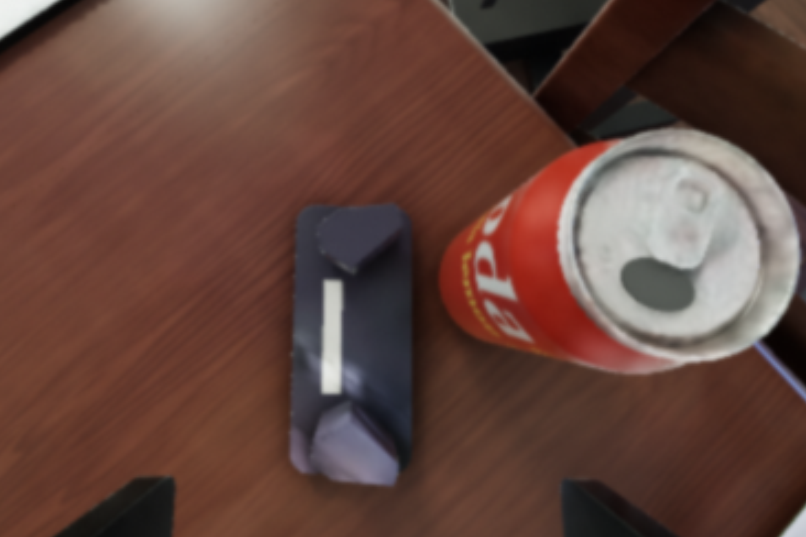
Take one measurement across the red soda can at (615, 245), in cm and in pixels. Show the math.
Real size ≈ 6.0 cm
Edge pixels: (594, 143), (642, 373)
Size in the image = √((642 − 594)² + (373 − 143)²) = 235 px
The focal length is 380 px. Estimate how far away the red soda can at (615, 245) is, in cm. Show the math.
Distance = focal length × real size / size in the image = 380 × 6.0 / 235 = 9.7 cm
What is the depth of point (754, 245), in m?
0.091
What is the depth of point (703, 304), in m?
0.089
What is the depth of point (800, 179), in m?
0.196
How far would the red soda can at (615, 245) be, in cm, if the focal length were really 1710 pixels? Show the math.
Distance = focal length × real size / size in the image = 1710 × 6.0 / 235 = 43.7 cm
